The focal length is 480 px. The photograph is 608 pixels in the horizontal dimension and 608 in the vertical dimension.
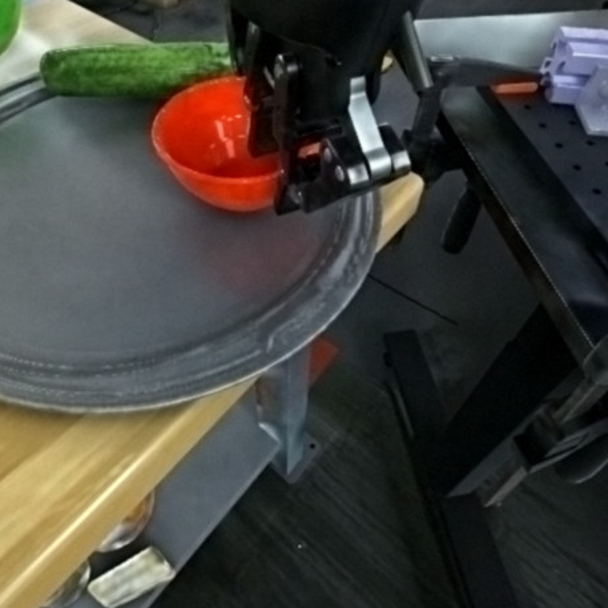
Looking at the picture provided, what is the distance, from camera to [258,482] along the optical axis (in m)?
0.969

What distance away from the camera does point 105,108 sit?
0.384 metres

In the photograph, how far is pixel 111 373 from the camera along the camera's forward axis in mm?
248

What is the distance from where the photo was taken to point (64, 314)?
272mm

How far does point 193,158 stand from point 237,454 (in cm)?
62.3

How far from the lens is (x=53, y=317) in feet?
0.890

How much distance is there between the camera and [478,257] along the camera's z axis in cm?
130.0

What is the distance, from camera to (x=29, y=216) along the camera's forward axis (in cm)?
31.3

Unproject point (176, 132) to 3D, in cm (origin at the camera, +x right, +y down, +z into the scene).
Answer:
(-8.7, -11.7, 31.2)

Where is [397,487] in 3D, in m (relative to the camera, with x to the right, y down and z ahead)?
(0.175, 0.340, 0.975)

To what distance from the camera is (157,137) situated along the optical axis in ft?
0.921

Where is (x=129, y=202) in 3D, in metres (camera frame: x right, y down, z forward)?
(-0.121, -0.071, 0.323)

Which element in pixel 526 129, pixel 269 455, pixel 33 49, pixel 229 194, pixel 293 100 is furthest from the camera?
pixel 269 455

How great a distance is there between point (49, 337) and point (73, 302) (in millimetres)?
24

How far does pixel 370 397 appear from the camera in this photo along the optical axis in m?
1.071

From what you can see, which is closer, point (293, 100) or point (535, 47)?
point (293, 100)

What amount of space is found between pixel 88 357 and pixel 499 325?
1.093 m

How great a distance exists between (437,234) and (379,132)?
1.224m

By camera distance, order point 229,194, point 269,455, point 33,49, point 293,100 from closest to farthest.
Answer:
point 293,100 → point 229,194 → point 33,49 → point 269,455

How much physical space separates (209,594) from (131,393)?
76.8cm

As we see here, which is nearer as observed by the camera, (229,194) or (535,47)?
(229,194)

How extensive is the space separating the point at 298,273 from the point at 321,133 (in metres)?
0.106
